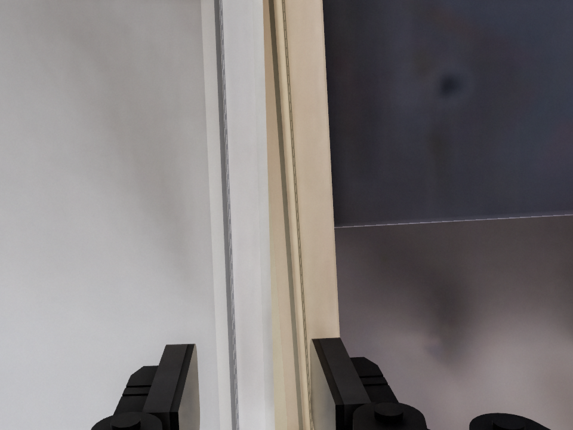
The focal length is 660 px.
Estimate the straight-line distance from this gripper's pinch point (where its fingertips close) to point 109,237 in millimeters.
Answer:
65

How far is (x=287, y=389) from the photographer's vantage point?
20.6 cm

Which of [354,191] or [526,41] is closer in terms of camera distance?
[526,41]

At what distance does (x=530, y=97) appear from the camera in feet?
0.557

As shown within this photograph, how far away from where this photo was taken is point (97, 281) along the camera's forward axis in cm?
19.0

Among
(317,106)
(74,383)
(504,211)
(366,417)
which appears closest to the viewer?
(366,417)

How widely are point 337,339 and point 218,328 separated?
4.4 cm

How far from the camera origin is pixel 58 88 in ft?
0.596

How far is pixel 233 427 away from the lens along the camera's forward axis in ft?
0.613

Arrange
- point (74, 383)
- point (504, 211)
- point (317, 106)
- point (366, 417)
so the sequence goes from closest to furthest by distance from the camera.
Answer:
1. point (366, 417)
2. point (317, 106)
3. point (504, 211)
4. point (74, 383)

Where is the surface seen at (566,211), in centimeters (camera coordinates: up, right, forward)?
(0.1, 7.2, 17.5)

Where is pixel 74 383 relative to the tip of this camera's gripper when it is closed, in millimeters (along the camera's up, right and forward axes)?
(-11, -57, 48)

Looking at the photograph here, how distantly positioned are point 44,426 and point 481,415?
14.6cm

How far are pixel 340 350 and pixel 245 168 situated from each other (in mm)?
45

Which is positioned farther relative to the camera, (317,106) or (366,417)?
(317,106)

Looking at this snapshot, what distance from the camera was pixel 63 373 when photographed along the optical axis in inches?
7.85

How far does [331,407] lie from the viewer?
12.5 cm

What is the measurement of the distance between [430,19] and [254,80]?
55 millimetres

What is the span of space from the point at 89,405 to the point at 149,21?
11.4 cm

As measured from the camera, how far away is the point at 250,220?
15.0 cm

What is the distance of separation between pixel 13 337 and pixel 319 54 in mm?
128

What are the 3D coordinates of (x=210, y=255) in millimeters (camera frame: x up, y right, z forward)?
(-11, -21, 180)

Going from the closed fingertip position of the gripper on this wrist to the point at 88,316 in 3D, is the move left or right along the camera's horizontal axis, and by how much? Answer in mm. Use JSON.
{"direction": "left", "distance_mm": 51}

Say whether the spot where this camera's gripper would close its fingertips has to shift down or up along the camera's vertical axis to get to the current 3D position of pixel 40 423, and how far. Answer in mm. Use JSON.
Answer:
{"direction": "down", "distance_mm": 25}

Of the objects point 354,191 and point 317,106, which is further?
point 354,191

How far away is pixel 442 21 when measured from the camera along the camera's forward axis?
17.0cm

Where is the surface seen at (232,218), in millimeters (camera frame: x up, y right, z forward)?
(-1, -12, 151)
